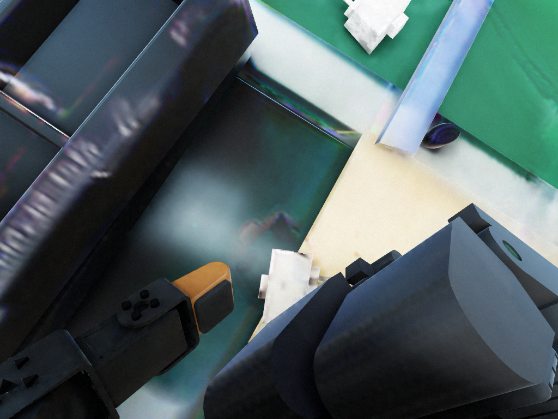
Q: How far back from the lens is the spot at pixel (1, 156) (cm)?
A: Around 17 cm.
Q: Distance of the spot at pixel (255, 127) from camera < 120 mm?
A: nope
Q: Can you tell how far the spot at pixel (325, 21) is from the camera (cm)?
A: The camera is 26 cm from the spot at pixel (325, 21).
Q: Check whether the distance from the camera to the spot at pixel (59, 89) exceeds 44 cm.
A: nope
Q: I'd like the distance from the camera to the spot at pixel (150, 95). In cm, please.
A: 16 cm from the camera.
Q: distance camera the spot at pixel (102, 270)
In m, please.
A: I'd say 0.21 m.
